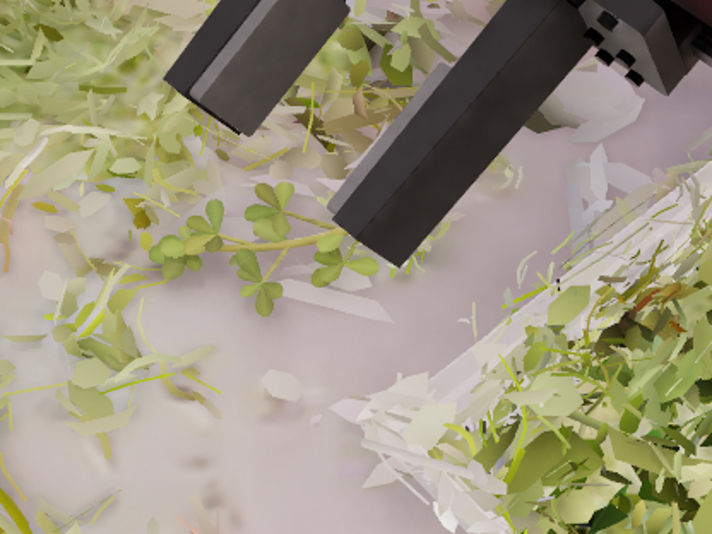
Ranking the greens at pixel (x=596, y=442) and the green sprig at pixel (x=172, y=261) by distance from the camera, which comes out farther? the green sprig
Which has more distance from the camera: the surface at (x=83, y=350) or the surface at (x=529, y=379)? the surface at (x=83, y=350)
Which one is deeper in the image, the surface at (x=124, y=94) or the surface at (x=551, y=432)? the surface at (x=124, y=94)
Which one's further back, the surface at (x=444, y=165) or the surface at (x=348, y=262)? the surface at (x=348, y=262)
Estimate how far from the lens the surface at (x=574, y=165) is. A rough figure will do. 0.39 m
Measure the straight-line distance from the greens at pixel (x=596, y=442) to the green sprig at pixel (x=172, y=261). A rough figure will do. 0.13 m
